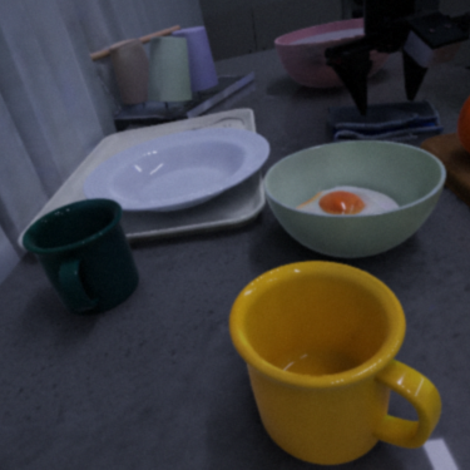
Determine the physical width of the green bowl @ [390, 166]. Around 118 millimeters
Distance from camera: which is greater, the dark green mug @ [99, 263] or the light green cup @ [176, 87]? The light green cup
Based on this photo, what's the distance between the dark green mug @ [99, 263] and the green bowl @ [390, 166]? Around 265 millimeters
open gripper how much for the yellow mug @ [288, 316]? Around 74 millimeters
Would you mind estimating how wide the dark green mug @ [99, 263] is? Around 68 millimeters
Edge to edge, how wide is the light green cup @ [176, 87]? Around 73 millimeters
